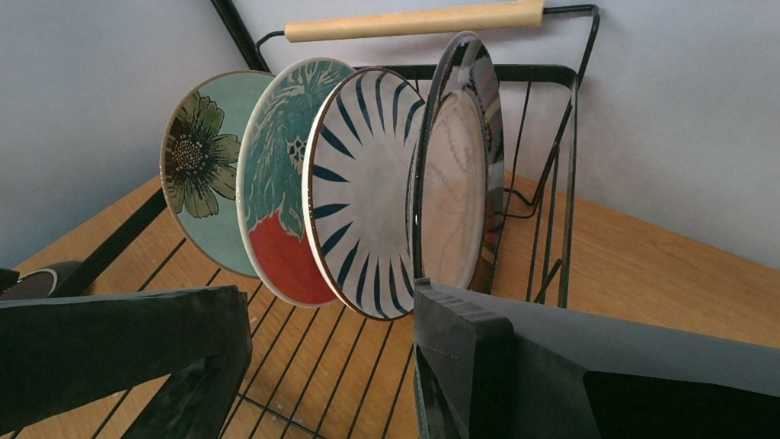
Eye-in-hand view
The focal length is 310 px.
<question>I'd like the distance from the camera to the black wire dish rack located at (378, 24). Give it in cm.</question>
<answer>28.3 centimeters</answer>
<question>I'd like the distance from the camera to pixel (410, 123). Give it in cm.</question>
<answer>29.4 centimeters</answer>
<question>I'd like the distance from the camera to pixel (395, 368). Give it in cm.</question>
<answer>28.2 centimeters</answer>
<question>I'd like the distance from the camera to pixel (686, 159). Give it in cm.</question>
<answer>25.9 centimeters</answer>
<question>distance left right from fingers to the black wire dish rack located at (378, 24)? Give it in cm.</question>
<answer>right: 0.3 centimeters</answer>
<question>How much should the hand move in the plane normal to the approach direction to point right at pixel (395, 368)? Give it in cm.</question>
<answer>right: 1.8 centimeters / down: 16.2 centimeters</answer>
<question>on the wrist cam picture how far up or down is pixel (686, 159) from where the fingers aim
Give it in cm.</question>
<answer>up: 2.5 centimeters</answer>
